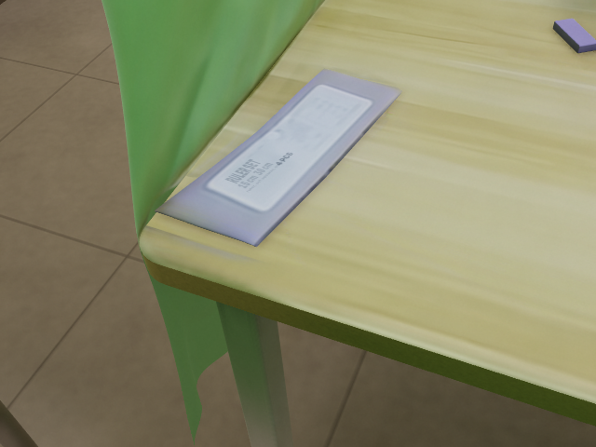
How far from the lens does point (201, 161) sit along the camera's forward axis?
0.541m

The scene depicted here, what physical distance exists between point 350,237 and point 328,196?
4.8cm

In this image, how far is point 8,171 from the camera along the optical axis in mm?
1697

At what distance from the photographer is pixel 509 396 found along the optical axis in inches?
15.71

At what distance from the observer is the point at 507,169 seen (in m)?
0.514

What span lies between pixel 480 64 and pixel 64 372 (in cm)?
101.7

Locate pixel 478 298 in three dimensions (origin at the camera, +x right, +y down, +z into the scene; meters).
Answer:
(0.123, 0.051, 0.426)

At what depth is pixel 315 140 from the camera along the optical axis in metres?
0.545

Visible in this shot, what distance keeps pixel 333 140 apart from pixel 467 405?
0.794 m

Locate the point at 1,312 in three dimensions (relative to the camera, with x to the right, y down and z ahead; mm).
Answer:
(-650, 195, 1367)

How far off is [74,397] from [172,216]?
0.870 metres

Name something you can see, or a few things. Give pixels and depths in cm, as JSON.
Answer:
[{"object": "purple eraser", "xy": [578, 33], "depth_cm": 63.5}]

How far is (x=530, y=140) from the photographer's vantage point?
538mm

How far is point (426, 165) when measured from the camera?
1.713 feet

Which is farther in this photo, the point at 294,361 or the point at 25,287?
the point at 25,287

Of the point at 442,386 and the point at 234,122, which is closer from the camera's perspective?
the point at 234,122

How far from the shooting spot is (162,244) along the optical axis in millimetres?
476

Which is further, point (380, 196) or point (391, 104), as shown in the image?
point (391, 104)
